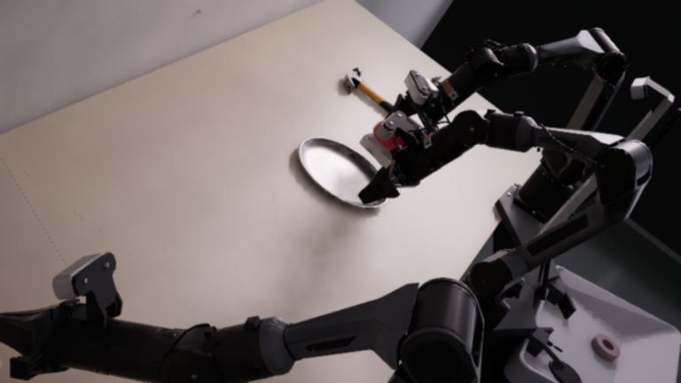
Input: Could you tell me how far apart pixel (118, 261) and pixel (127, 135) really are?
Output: 0.32 m
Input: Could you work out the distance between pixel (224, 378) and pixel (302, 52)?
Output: 1.42 m
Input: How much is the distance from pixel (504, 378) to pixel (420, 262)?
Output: 0.31 m
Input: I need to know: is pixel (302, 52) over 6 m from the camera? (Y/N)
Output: N
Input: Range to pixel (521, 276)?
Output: 1.66 m
